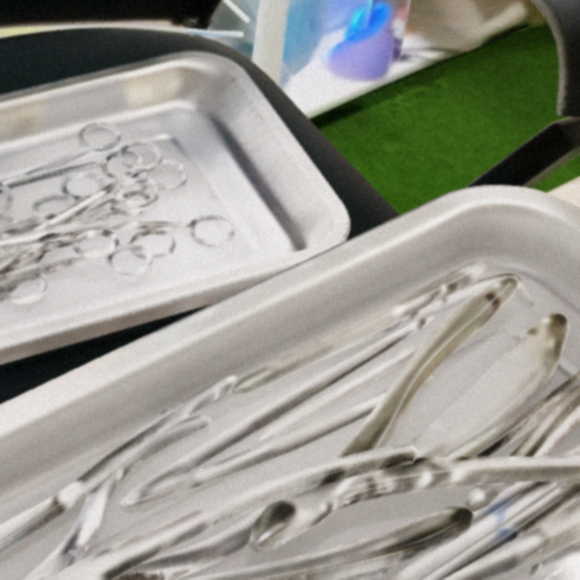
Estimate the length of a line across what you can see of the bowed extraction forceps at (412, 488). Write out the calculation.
Physical size ≈ 10.9 cm
Edge pixels: (254, 523), (565, 455)
Size in the image = √((565 − 254)² + (523 − 455)²) = 318 px
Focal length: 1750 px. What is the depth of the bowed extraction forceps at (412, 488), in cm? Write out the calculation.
Depth = focal length × physical size / size in the image = 1750 × 10.9 / 318 = 60.0 cm
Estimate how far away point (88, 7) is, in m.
1.262
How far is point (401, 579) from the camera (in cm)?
55.6
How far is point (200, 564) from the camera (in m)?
0.559
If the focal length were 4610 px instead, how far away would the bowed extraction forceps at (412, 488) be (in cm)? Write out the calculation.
Depth = focal length × physical size / size in the image = 4610 × 10.9 / 318 = 158.0 cm
